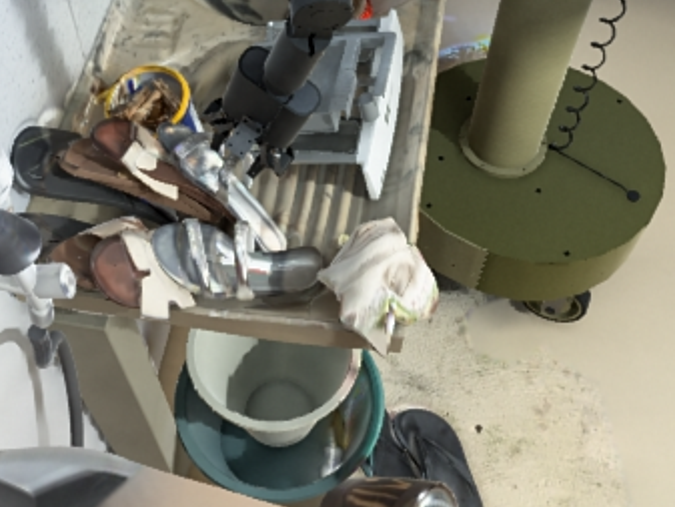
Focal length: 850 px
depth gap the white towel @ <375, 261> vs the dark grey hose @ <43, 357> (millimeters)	185
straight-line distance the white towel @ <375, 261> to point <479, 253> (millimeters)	788
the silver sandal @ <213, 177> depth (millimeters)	1143
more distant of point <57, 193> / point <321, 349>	point <321, 349>
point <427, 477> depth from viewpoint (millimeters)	1814
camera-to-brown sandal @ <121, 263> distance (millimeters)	1008
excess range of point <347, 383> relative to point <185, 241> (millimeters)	528
